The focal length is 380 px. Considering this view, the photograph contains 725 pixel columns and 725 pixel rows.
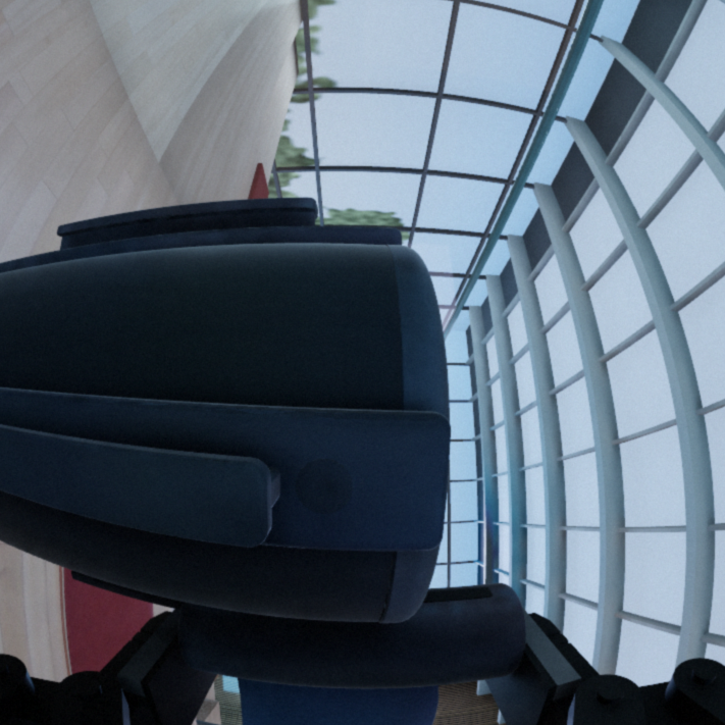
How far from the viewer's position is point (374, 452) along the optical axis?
30 millimetres

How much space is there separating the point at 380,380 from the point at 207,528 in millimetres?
20

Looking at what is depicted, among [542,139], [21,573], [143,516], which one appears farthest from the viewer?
[21,573]

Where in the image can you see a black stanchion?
(58, 391)

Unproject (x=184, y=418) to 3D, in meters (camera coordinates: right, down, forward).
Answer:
(-0.015, 0.005, 0.030)

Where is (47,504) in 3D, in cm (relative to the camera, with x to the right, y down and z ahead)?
(-2.7, 1.2, 2.3)

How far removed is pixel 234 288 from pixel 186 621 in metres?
0.062

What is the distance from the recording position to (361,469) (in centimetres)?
3.0

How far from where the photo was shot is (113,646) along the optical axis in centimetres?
90.0

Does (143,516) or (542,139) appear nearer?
(143,516)

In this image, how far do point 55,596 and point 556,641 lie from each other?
1323 millimetres

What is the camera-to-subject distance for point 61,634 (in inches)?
26.33

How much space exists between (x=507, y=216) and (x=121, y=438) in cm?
46.0

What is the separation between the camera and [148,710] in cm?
3.8

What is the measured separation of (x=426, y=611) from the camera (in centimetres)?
5.9

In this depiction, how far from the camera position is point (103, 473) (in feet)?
0.076

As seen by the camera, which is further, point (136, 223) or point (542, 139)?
point (542, 139)

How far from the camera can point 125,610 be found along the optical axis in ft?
3.444
